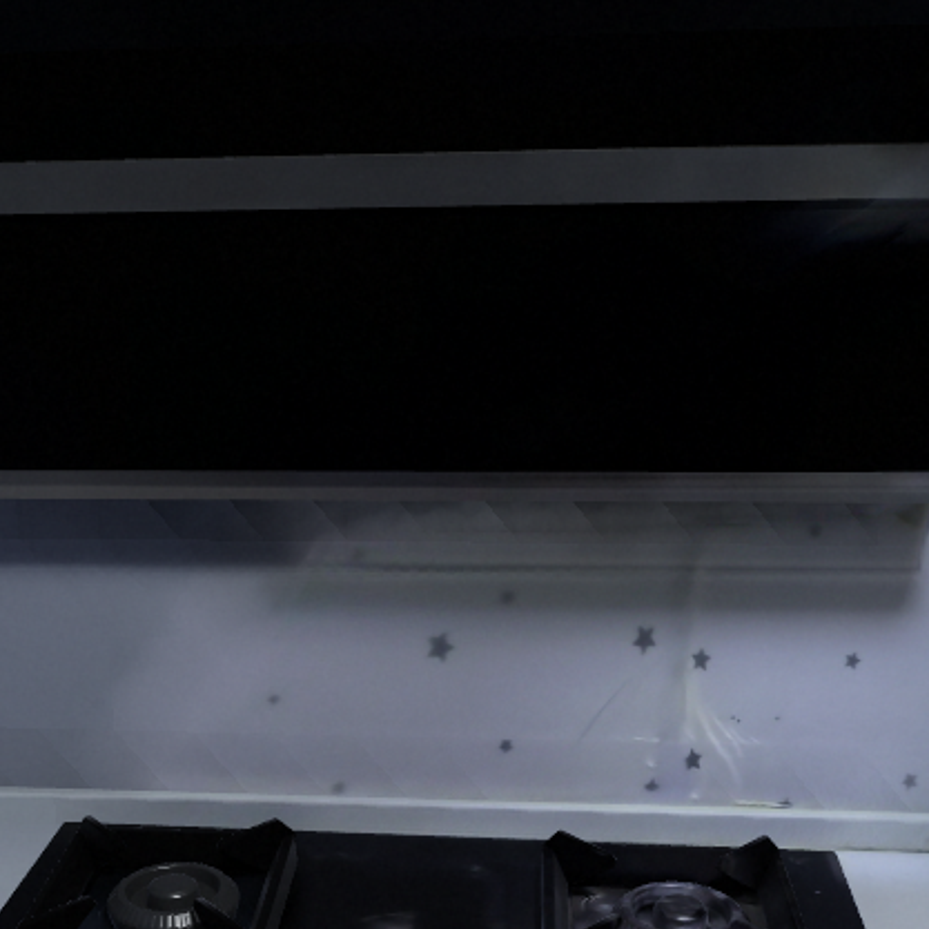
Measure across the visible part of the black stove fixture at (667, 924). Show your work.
Physical span ≈ 21.5 cm
Opposite edges: (541, 922), (806, 928)
Span in pixels = √((806 − 541)² + (928 − 922)²) = 265 px
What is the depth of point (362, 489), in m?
1.332
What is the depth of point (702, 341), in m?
1.173
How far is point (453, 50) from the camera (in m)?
1.009
